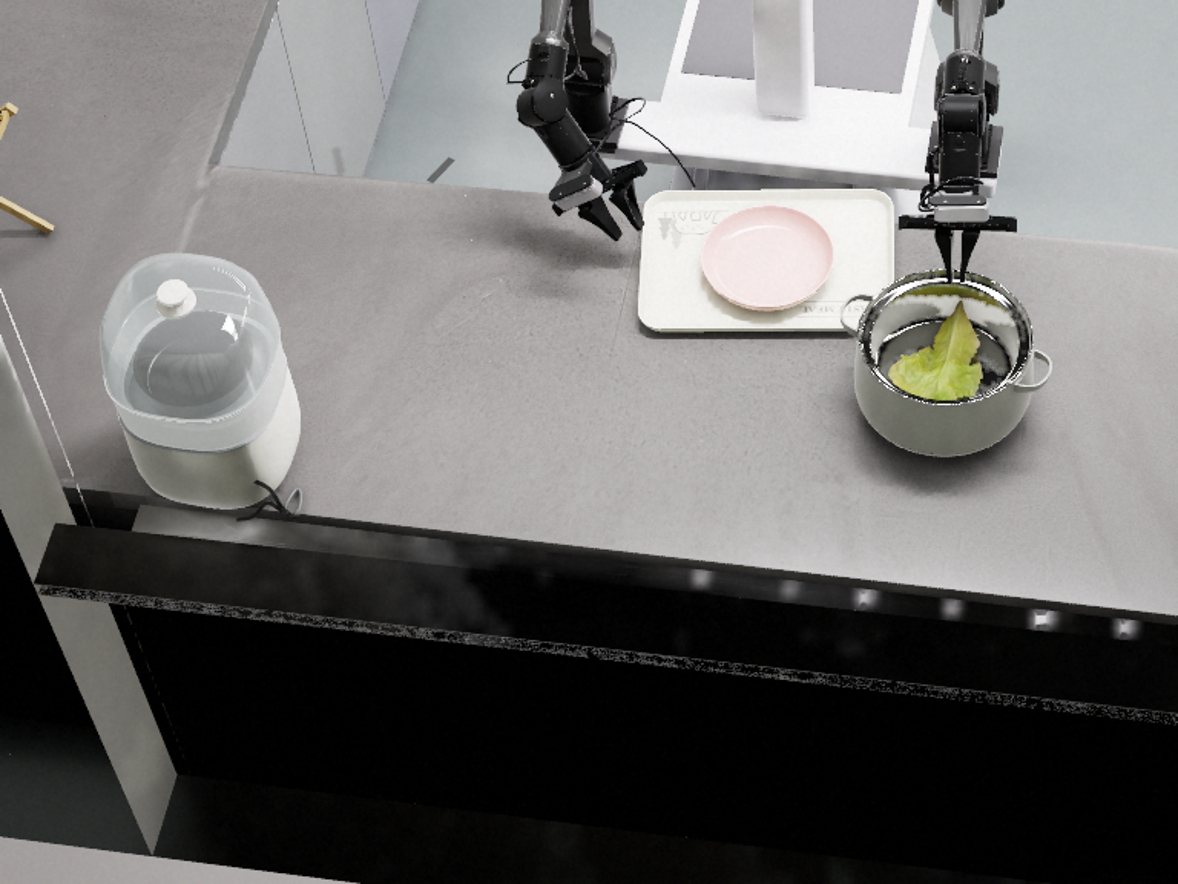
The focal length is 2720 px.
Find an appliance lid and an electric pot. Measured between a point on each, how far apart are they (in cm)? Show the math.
Appliance lid: at (220, 330), depth ~ 361.0 cm
Electric pot: at (1010, 385), depth ~ 372.8 cm
Difference in the image plane ~ 107.0 cm
Depth difference = 372.8 - 361.0 = 11.8 cm
Straight-line distance = sqrt(difference in the image plane**2 + depth difference**2) = sqrt(107.0**2 + 11.8**2) = 107.6 cm
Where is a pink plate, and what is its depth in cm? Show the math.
Position in the image: (735, 250)
Edges: (701, 257), (834, 257)
Size in pixels = 834 - 701 = 133 px
True size ~ 19.7 cm
Distance = focal length * true size / size in pixels = 2720 * 19.7 / 133 = 402.9 cm
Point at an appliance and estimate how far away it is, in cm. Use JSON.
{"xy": [169, 430], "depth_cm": 369.1}
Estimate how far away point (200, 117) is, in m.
4.33
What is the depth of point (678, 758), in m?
4.24
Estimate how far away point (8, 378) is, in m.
3.68
